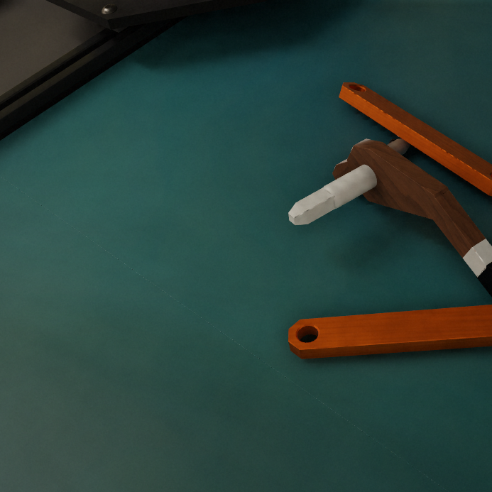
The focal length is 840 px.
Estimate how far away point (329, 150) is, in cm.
37.8
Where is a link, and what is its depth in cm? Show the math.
Position in the image: (456, 329)
Endpoints: (437, 308), (439, 349)
Apparent span = √((439 - 437)² + (349 - 308)²) = 41 px
Physical span ≈ 1.5 cm
Depth = focal length · physical span / apparent span = 840 · 1.5 / 41 = 30.7 cm
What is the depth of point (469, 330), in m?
0.29
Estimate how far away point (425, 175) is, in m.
0.31
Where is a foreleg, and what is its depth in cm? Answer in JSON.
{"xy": [407, 193], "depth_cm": 31.5}
